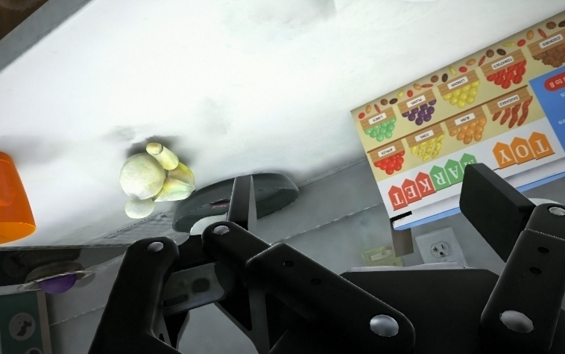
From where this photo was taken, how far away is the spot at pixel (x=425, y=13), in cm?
~37.9 cm

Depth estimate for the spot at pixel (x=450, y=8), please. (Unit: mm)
~384 mm

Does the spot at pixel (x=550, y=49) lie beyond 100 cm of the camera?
no

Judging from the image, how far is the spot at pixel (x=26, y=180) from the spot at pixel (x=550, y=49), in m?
~0.637 m

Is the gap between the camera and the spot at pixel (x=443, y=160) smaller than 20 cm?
no

